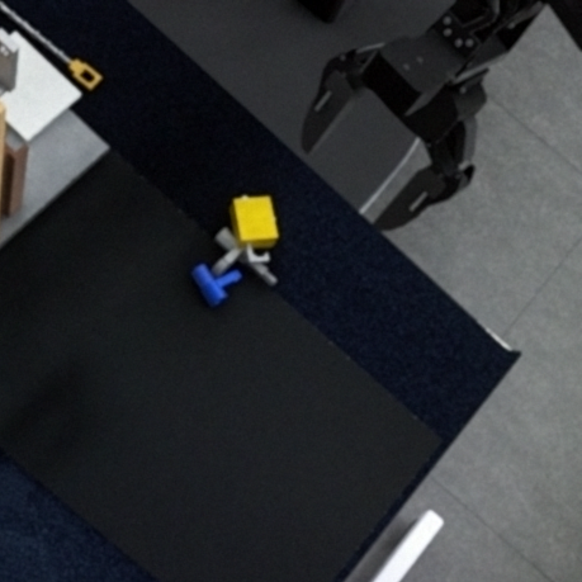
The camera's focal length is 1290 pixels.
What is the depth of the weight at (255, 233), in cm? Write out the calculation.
Actual size ≈ 6.6 cm
Edge pixels: (248, 198), (261, 262)
Apparent size = √((261 − 248)² + (262 − 198)²) = 65 px
Distance = focal length × actual size / apparent size = 1290 × 6.6 / 65 = 131.0 cm
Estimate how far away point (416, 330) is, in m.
1.286
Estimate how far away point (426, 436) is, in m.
1.252
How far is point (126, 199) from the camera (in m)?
1.276
